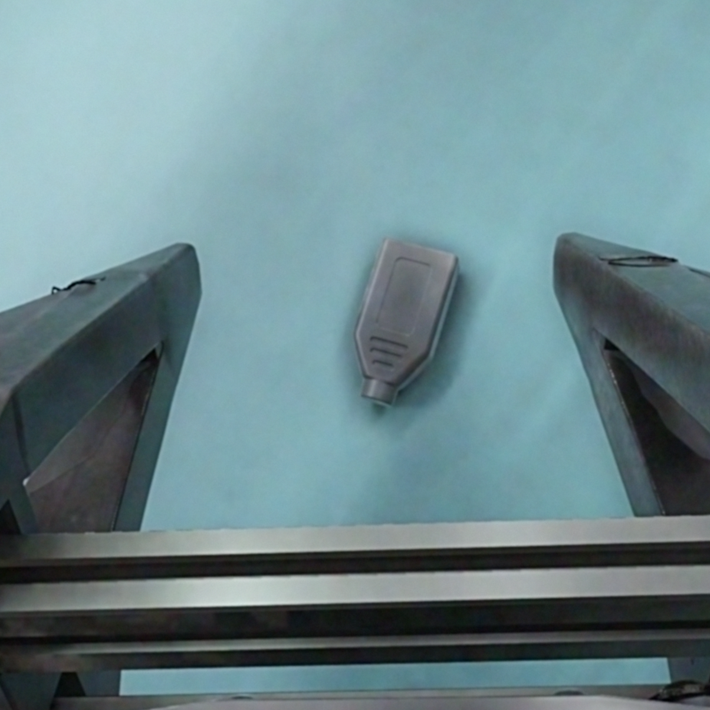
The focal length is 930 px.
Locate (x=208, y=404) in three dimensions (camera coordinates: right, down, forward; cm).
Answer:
(-3.4, 1.1, 21.3)

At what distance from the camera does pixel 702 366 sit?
0.11 metres

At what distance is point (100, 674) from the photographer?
0.12 m

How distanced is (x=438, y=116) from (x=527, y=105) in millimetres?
21

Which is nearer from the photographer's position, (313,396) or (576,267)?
(576,267)

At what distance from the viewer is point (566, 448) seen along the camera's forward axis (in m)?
0.20

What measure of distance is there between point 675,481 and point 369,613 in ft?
0.20

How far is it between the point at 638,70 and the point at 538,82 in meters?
0.02

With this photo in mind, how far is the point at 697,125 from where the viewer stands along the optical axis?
0.683 feet

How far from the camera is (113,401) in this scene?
5.67 inches

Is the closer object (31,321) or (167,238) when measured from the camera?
(31,321)

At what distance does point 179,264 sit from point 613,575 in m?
0.09

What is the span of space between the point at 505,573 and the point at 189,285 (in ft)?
0.30

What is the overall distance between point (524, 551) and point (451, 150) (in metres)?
0.14

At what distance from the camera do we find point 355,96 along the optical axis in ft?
0.73

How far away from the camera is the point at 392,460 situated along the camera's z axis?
0.669 feet

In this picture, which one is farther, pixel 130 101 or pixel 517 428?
pixel 130 101

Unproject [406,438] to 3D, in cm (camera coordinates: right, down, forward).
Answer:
(1.1, 1.8, 20.4)

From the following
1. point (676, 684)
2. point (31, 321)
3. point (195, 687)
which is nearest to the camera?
point (676, 684)

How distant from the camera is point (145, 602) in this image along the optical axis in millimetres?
86

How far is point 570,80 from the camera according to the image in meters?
0.21

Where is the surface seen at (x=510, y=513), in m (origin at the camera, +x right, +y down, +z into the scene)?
(0.033, 0.034, 0.198)

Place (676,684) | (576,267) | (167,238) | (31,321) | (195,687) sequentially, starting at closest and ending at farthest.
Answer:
(676,684), (31,321), (576,267), (195,687), (167,238)
